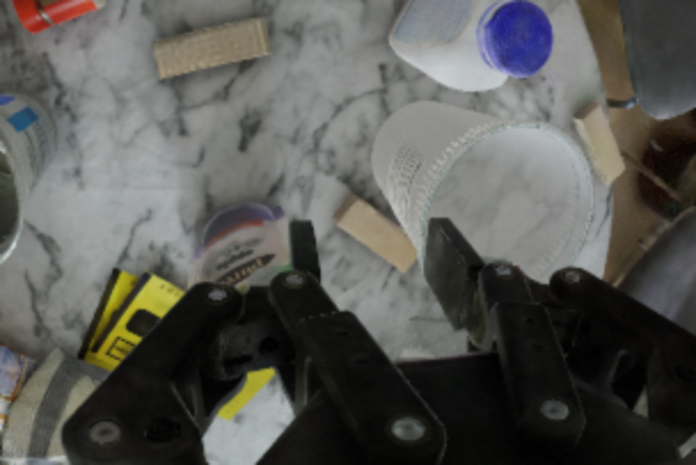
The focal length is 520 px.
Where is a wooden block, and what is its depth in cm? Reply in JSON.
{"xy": [165, 56], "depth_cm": 33.0}
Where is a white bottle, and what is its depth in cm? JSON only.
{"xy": [426, 37], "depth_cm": 28.7}
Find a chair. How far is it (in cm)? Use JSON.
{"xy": [674, 49], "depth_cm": 69.3}
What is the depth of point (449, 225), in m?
0.16
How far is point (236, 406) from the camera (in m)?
0.46
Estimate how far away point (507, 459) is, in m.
0.07
